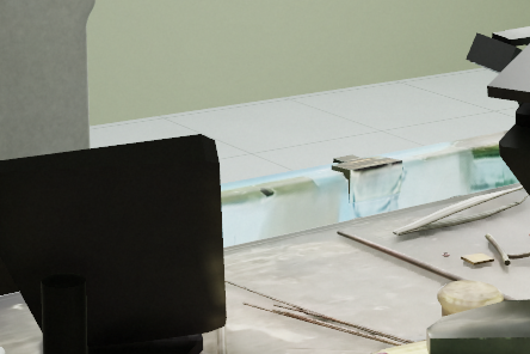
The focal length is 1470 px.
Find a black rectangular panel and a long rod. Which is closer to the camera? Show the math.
Black rectangular panel: pixel (122, 279), depth ≈ 63.2 cm
Long rod: pixel (398, 256), depth ≈ 82.3 cm
Comparison: 63.2 < 82.3
Closer to the camera: black rectangular panel
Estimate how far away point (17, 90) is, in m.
1.162
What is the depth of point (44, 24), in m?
1.161
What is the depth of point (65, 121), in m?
1.197
